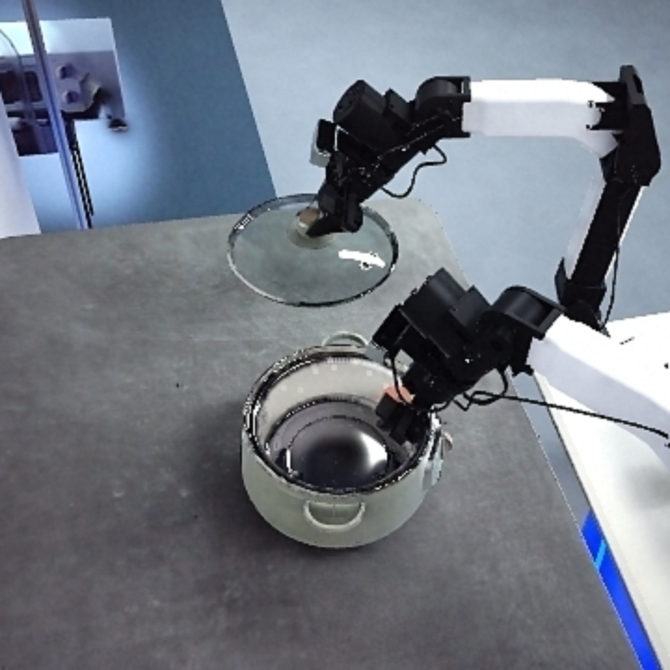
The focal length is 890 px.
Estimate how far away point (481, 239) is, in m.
2.731
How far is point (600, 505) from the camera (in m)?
1.209
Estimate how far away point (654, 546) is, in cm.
117.0
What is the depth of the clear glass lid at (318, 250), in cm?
122.5
